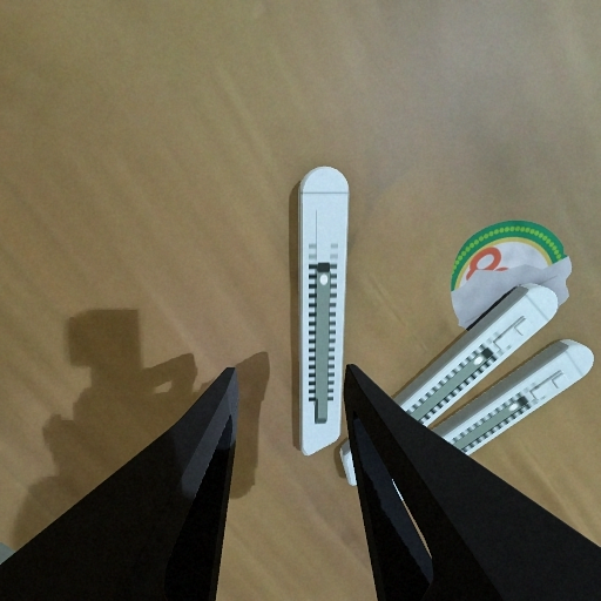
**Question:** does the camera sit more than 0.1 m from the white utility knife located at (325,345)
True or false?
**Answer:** true

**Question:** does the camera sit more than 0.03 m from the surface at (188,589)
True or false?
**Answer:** true

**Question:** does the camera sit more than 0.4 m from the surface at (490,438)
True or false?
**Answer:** false

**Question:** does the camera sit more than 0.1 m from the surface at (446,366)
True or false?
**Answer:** true

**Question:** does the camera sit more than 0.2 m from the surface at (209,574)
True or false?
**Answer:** false

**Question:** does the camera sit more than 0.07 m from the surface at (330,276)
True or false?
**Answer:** true

